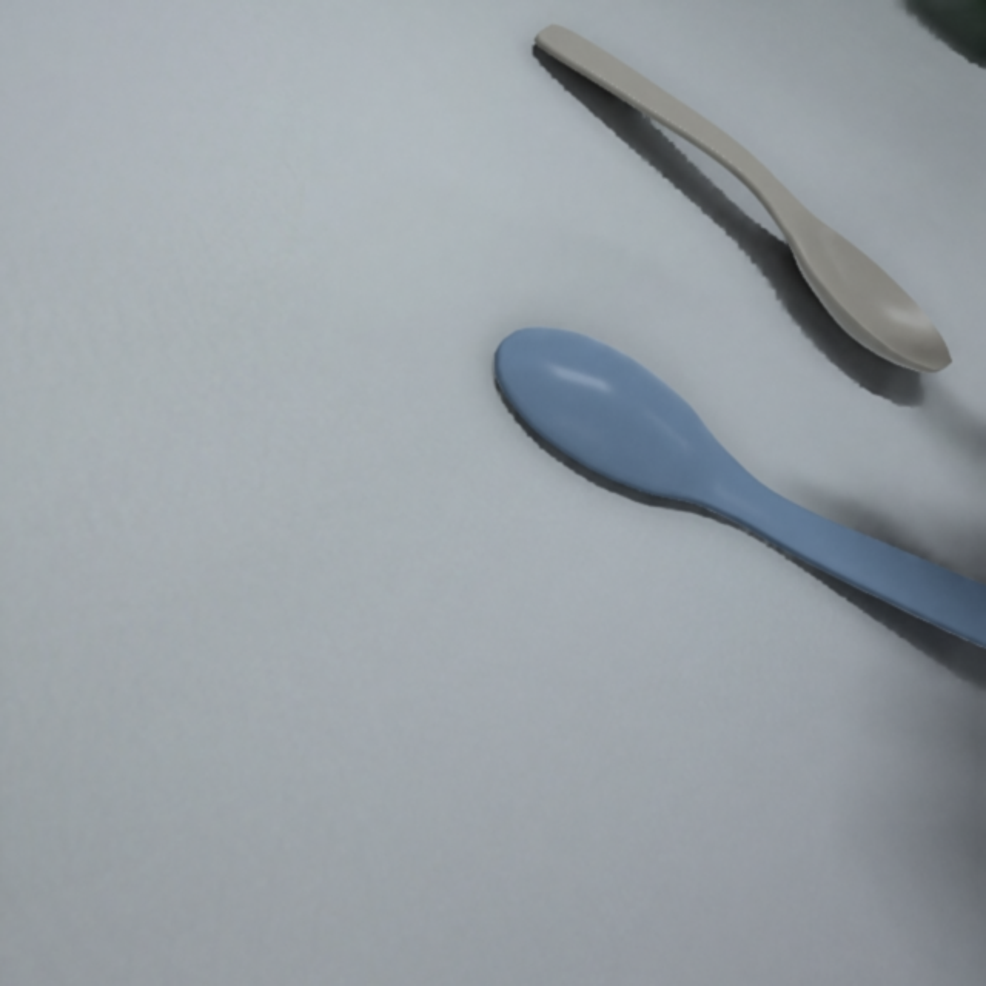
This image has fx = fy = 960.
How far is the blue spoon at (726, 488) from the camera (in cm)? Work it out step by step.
Real size ≈ 13.5 cm
Opposite edges: (500, 342), (953, 634)
Size in pixels = sqrt((953 - 500)^2 + (634 - 342)^2) = 539 px
Depth = focal length * real size / size in pixels = 960 * 13.5 / 539 = 24.0 cm
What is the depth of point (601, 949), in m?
0.181
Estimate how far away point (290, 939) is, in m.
0.159
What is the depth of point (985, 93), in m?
0.399
